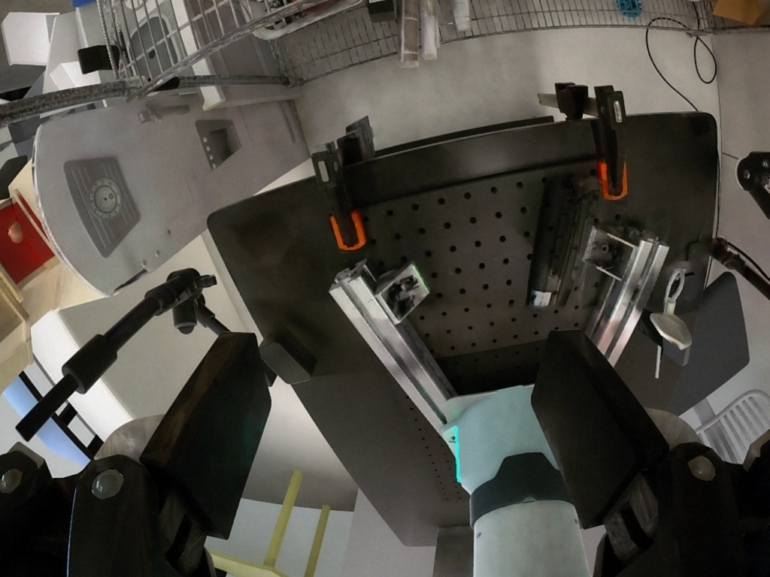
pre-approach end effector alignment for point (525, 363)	right by 17 cm, down by 21 cm
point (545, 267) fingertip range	31 cm
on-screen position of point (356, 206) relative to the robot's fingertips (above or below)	above
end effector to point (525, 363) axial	27 cm
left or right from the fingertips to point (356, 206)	left
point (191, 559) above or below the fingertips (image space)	below
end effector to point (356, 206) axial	28 cm
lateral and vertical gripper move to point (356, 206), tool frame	left by 3 cm, down by 2 cm
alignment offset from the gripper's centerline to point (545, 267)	right by 16 cm, down by 7 cm
